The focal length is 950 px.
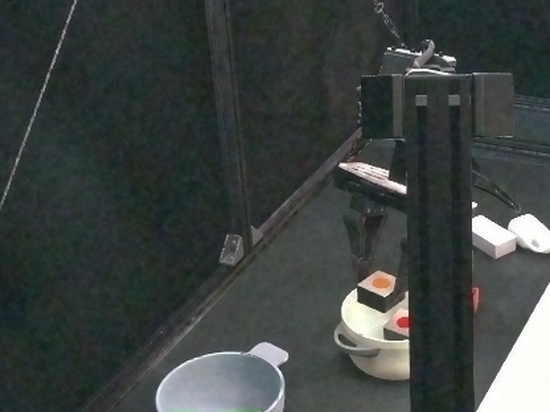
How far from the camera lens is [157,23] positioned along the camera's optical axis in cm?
98.8

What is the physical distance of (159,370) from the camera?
41.14 inches

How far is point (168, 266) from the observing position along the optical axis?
3.569 ft

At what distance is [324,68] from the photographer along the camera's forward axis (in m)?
1.365

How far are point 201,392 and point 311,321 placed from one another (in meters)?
0.171

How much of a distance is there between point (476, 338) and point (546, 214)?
0.298 metres

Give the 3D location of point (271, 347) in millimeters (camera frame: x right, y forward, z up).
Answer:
(-2, 975, -143)

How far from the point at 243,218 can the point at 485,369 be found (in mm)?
351

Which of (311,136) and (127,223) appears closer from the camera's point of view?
(127,223)

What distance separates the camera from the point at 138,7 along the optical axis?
3.130 feet

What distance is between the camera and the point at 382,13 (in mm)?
1466

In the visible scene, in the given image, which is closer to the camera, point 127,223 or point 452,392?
point 452,392

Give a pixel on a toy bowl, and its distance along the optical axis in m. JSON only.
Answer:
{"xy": [259, 374], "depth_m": 0.971}

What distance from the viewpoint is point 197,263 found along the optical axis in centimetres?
114.4

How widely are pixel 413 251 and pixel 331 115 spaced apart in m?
0.853

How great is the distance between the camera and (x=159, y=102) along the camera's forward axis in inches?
39.96

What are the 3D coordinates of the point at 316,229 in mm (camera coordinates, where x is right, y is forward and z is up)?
(56, 1277, -31)
